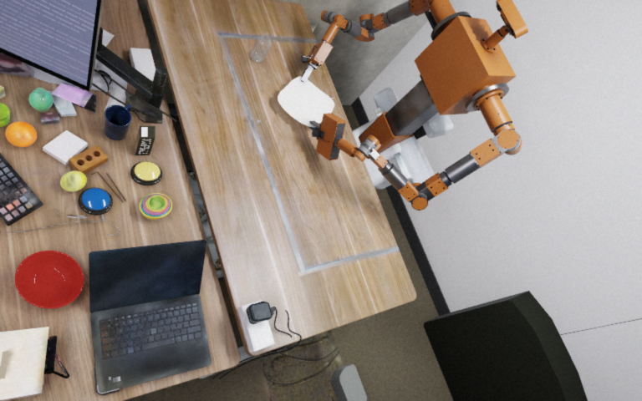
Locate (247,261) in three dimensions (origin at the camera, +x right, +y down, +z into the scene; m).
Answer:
(-0.244, 0.205, 1.456)

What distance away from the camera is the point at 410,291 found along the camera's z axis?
172.9cm

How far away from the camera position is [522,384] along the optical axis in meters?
2.25

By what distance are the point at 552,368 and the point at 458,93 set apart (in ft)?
4.66

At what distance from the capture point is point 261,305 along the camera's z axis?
4.308 feet

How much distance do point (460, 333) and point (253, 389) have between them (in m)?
1.22

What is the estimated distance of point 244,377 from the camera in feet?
7.04

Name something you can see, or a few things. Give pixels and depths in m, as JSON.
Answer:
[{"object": "blue button", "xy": [90, 199], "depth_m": 1.319}, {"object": "black laptop", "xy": [133, 291], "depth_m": 1.253}, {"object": "yellow button", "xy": [154, 175], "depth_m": 1.447}, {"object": "red bowl", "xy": [53, 286], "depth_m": 1.209}, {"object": "white plate", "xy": [299, 95], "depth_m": 1.815}, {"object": "white box", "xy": [67, 150], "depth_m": 1.357}]

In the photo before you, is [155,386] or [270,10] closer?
[155,386]

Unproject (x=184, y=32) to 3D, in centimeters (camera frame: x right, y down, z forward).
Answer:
(-53.9, -66.5, 172.1)

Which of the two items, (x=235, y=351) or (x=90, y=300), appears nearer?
(x=90, y=300)

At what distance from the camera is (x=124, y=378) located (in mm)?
1195

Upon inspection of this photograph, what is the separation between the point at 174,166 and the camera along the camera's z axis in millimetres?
1527

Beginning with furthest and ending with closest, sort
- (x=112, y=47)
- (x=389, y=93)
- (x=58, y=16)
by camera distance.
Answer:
(x=389, y=93), (x=112, y=47), (x=58, y=16)

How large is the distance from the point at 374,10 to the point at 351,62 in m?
0.44

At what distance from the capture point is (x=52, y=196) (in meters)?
1.30

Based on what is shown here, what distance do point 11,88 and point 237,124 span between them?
0.72m

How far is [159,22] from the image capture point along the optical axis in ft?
5.52
